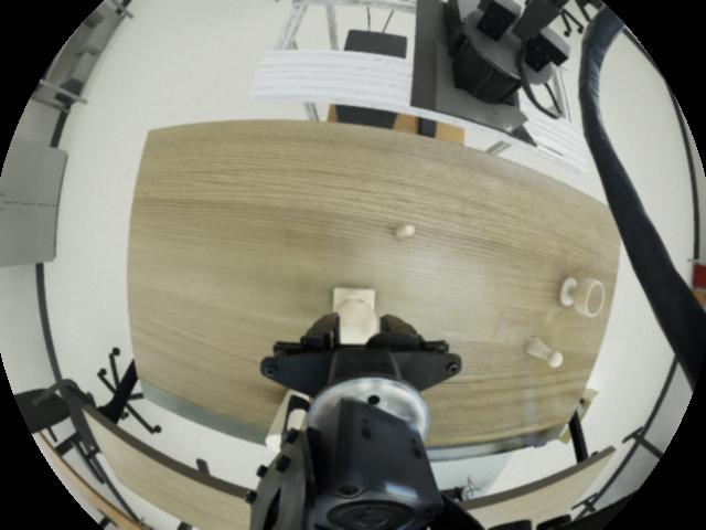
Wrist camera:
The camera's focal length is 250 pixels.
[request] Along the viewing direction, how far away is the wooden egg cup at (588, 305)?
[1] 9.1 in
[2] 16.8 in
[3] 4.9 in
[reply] 1
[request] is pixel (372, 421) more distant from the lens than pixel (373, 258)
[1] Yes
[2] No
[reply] 2
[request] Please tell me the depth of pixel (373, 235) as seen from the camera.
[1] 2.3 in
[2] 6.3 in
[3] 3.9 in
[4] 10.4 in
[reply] 4
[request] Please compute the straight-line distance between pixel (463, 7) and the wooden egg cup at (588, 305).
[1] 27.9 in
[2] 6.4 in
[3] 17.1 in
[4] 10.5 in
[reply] 3
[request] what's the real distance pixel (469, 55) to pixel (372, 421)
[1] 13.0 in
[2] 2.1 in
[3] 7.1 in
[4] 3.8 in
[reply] 1
